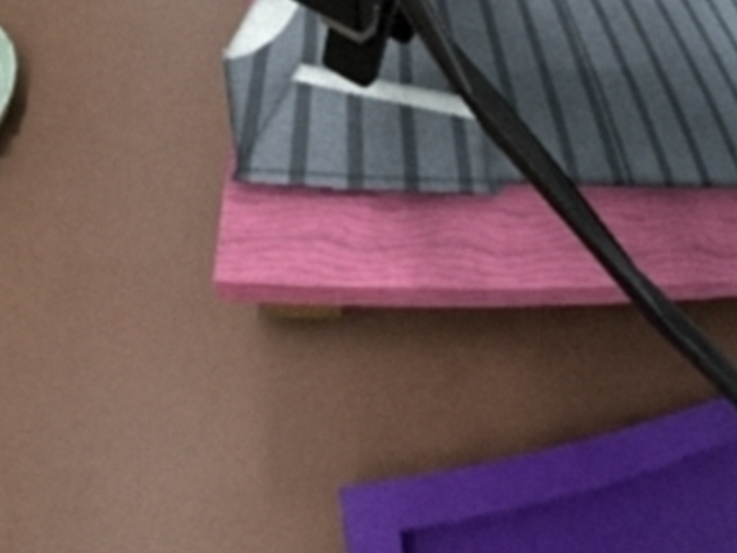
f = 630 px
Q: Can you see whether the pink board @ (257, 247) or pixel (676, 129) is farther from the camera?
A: pixel (676, 129)
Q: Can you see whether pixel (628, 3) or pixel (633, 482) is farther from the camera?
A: pixel (628, 3)
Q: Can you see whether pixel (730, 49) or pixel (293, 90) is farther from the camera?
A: pixel (730, 49)
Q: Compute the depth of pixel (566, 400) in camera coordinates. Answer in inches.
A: 13.7
